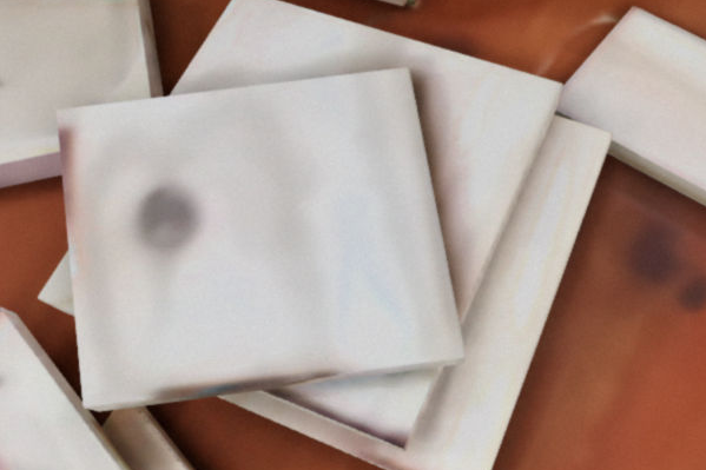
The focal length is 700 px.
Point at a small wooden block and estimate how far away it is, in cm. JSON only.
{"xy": [258, 226], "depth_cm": 18.6}
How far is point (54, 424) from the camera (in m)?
0.19
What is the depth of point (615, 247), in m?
0.22
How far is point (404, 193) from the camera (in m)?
0.19
